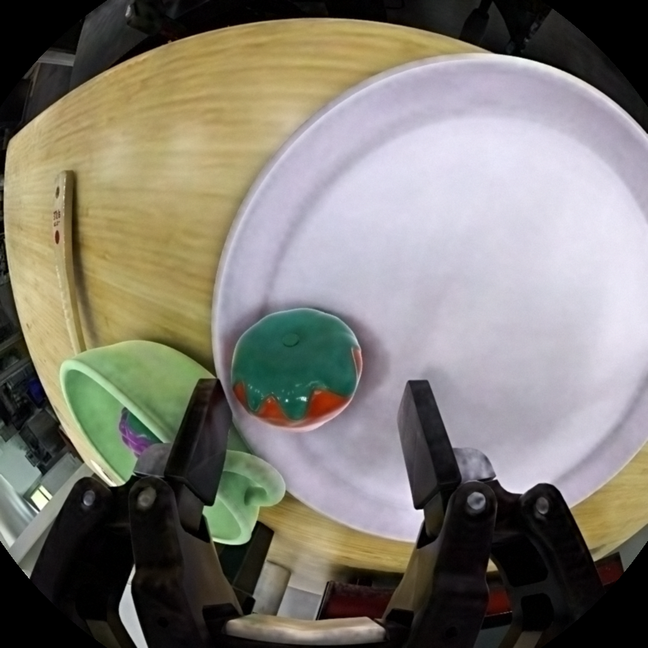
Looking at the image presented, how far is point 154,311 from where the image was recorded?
0.443ft

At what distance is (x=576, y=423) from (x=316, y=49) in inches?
8.56

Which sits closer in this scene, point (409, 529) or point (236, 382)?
point (236, 382)

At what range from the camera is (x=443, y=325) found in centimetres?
9.6

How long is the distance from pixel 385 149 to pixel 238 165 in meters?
0.058

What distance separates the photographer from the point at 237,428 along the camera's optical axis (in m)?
0.116

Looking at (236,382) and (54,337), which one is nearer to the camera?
(236,382)

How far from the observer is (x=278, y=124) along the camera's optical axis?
83mm

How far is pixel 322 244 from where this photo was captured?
0.313 ft

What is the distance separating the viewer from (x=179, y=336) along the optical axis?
137 mm

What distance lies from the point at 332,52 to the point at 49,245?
0.275 meters

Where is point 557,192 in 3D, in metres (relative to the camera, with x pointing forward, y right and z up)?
(0.064, 0.086, 0.048)

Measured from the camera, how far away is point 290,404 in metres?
0.071

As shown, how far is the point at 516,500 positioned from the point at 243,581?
9.73 inches

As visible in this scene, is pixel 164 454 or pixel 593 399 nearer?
pixel 164 454

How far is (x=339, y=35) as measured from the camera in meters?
0.061

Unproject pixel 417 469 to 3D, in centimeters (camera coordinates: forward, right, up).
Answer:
(6.5, 2.6, -4.1)

